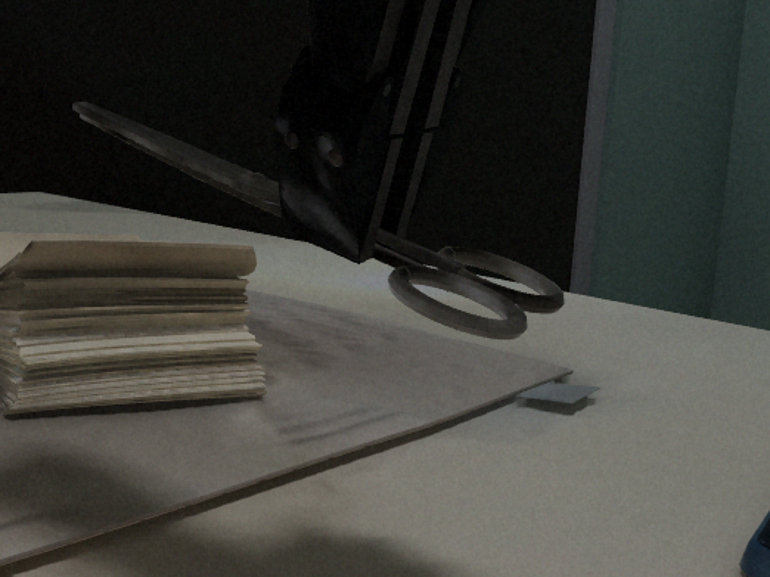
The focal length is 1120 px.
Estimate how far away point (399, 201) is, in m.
0.32
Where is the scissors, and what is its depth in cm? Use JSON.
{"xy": [547, 303], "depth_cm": 30.4}
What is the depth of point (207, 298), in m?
0.52
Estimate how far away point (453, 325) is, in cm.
28.1
